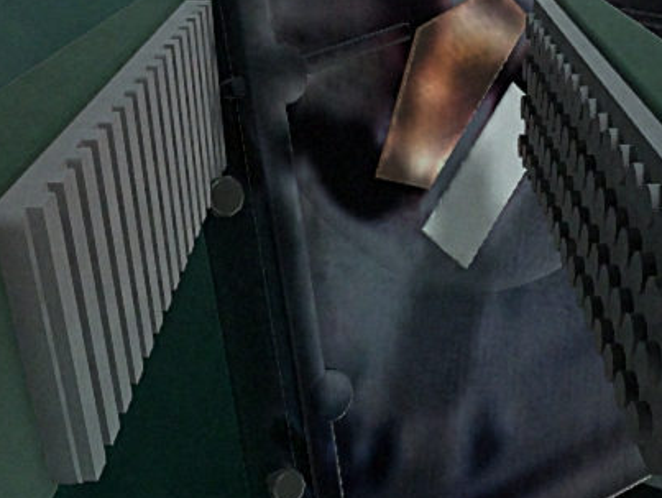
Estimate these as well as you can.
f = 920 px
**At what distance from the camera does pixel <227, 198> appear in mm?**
116

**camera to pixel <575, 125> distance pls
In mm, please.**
91

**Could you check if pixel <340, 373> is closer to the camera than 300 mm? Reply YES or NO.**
YES

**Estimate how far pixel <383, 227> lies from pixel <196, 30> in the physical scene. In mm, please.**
40

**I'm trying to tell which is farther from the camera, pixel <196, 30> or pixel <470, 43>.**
pixel <470, 43>

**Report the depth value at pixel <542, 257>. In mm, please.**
151

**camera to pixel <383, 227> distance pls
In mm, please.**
133

